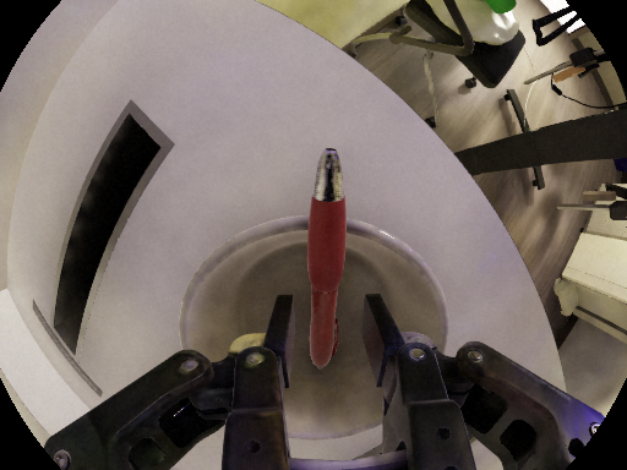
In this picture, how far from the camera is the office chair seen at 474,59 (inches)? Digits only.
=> 17.3
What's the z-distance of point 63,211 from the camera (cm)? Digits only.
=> 14.2
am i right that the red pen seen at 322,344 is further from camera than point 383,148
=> No.
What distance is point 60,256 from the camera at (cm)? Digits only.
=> 14.8
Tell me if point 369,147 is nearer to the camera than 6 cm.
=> No.
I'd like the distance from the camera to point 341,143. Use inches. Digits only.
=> 5.5
